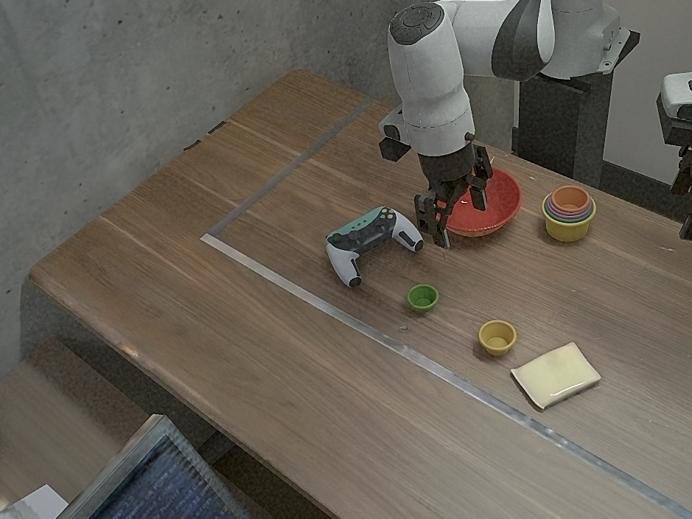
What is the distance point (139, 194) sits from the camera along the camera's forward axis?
1.600m

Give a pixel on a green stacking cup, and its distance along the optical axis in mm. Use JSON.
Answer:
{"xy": [418, 293], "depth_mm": 1321}

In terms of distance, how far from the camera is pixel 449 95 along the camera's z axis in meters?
1.022

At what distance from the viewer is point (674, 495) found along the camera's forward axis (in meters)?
1.056

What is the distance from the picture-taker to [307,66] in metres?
1.861

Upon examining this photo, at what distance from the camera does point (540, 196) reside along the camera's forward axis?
1.452m

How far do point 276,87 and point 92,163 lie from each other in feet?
1.499

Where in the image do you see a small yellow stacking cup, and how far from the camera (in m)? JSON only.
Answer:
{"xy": [502, 337], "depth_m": 1.252}

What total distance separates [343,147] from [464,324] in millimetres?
500

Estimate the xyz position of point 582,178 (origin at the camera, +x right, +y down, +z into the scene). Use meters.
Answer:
(0.531, -0.181, 1.847)

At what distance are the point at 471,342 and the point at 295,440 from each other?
305 mm

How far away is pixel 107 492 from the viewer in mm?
813

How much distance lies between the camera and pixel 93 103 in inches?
57.73

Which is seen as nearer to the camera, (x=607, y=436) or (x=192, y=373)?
(x=607, y=436)

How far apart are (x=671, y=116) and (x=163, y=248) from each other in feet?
2.945

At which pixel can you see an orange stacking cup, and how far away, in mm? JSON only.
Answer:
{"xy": [573, 203], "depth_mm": 1375}

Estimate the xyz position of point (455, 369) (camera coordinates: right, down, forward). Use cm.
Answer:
(16.4, 16.5, 122.9)

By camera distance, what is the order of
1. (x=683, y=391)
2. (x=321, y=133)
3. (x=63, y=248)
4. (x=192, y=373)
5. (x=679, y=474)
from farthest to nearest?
(x=321, y=133) → (x=63, y=248) → (x=192, y=373) → (x=683, y=391) → (x=679, y=474)

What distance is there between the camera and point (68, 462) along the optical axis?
141.0 centimetres

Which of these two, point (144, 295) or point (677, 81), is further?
point (144, 295)
